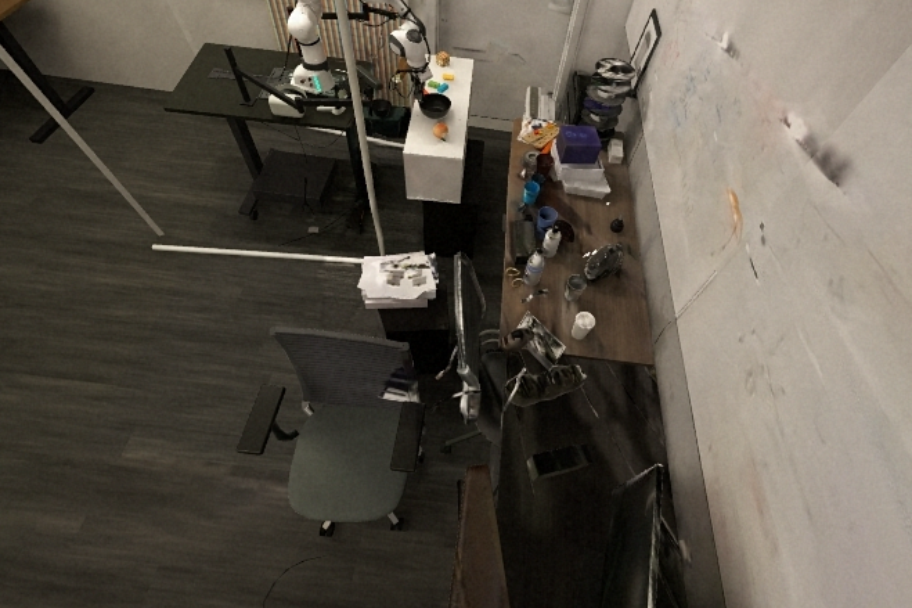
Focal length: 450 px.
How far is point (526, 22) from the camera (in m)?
3.071
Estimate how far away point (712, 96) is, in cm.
160.7
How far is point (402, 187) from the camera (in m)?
3.258
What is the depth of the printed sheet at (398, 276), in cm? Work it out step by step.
Physical size ≈ 31.4 cm
Edge pixels: (359, 281), (431, 273)
Apparent size = sqrt((431 - 359)^2 + (281 - 273)^2) = 72 px
Depth = focal length * physical size / apparent size = 450 * 31.4 / 72 = 196.2 cm
